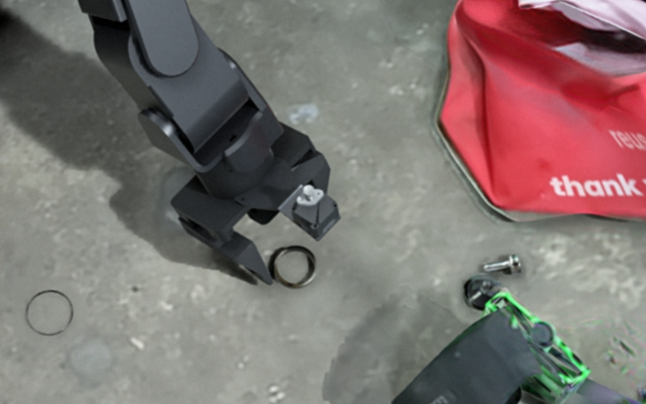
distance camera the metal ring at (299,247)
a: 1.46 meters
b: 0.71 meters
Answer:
a
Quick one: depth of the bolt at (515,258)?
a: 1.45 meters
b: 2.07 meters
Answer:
a
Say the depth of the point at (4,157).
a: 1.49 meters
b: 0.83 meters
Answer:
a
